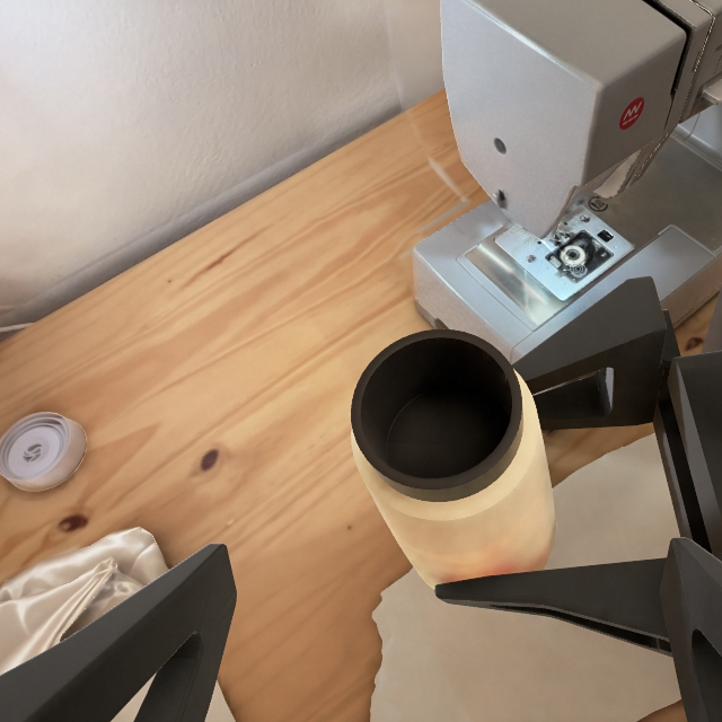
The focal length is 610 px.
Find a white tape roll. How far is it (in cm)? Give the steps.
Position in the image: (34, 442)
Edge pixels: (13, 423), (68, 478)
Apparent span = sqrt((68 - 13)^2 + (478 - 423)^2) = 78 px
True span ≈ 6.3 cm
Depth = focal length * true span / apparent span = 610 * 6.3 / 78 = 49.3 cm
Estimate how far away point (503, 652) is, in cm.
41.3
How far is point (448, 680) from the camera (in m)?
0.41
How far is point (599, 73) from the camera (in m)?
0.27
